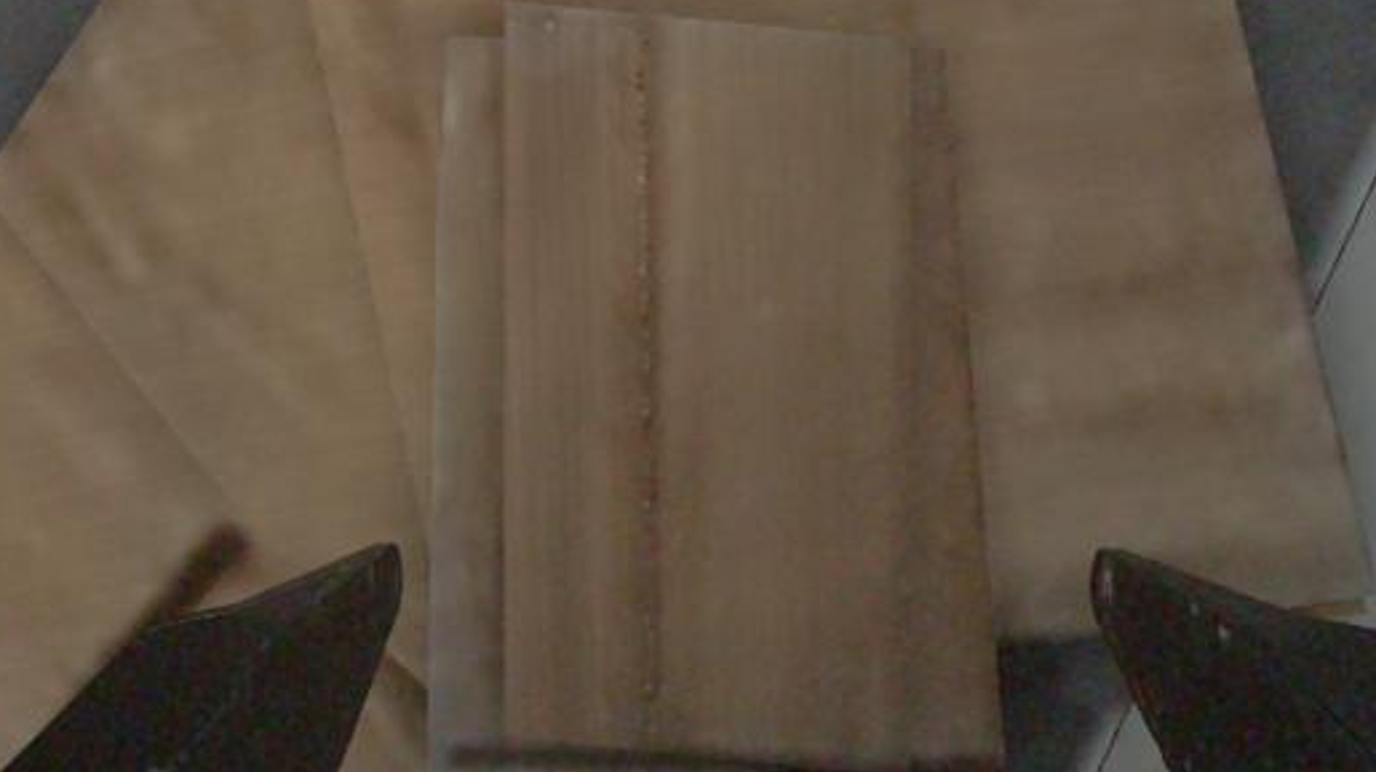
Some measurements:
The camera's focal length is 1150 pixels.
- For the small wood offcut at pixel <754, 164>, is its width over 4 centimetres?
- Yep
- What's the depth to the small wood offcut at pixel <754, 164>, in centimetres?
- Approximately 17.8 centimetres.
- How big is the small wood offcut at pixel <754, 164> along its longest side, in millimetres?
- I'd guess 114 millimetres.
